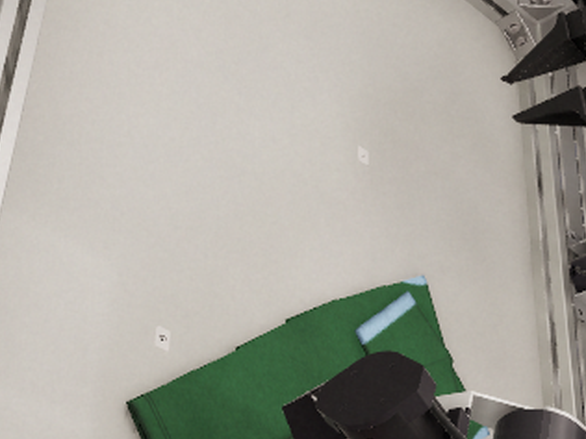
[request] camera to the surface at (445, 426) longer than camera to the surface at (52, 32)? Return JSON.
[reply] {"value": false}
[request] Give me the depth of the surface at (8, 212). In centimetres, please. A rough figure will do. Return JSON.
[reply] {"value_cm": 89}
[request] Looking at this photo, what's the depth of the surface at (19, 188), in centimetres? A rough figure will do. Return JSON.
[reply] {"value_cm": 91}
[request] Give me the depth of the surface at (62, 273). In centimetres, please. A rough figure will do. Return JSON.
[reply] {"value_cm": 90}
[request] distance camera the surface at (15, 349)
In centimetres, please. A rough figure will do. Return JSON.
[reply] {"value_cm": 85}
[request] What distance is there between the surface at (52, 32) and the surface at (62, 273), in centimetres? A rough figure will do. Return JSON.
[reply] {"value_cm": 22}
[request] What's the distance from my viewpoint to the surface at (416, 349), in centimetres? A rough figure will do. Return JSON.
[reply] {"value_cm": 117}
